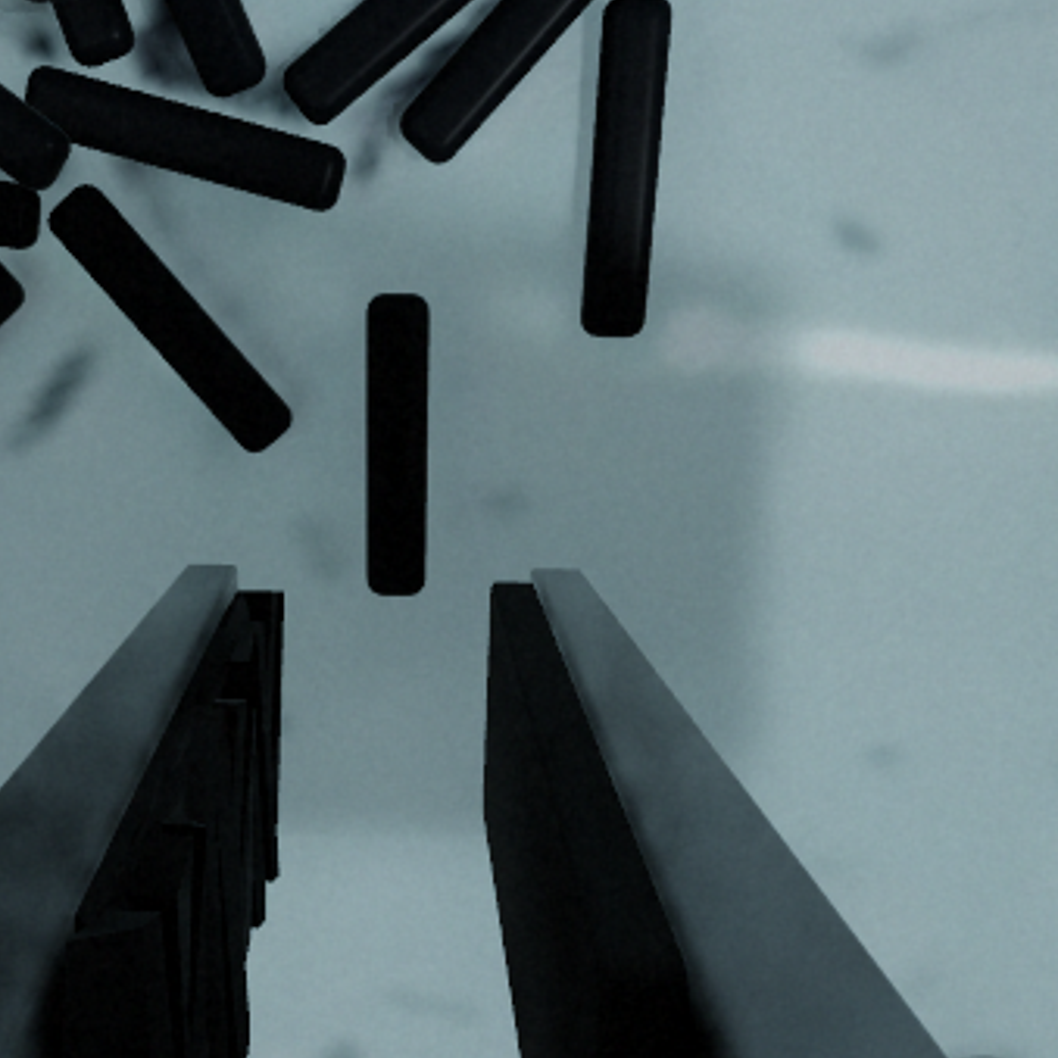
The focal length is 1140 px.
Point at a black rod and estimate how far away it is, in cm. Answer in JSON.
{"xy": [394, 369], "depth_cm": 9.5}
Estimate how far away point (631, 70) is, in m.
0.088
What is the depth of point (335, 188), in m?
0.092
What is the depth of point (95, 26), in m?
0.089
